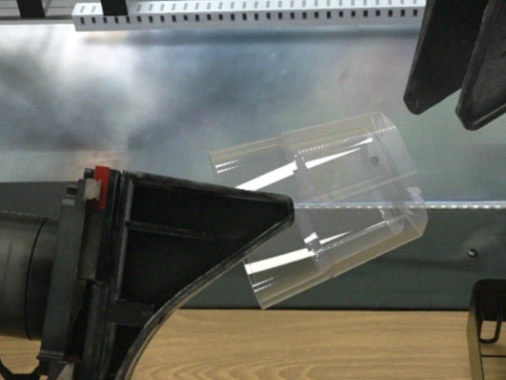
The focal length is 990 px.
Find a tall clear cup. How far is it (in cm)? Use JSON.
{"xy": [370, 167], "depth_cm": 47.3}
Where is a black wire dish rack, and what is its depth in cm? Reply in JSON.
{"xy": [491, 306], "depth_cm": 79.7}
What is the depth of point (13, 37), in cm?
124.5
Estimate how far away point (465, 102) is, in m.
0.46
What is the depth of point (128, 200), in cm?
44.2
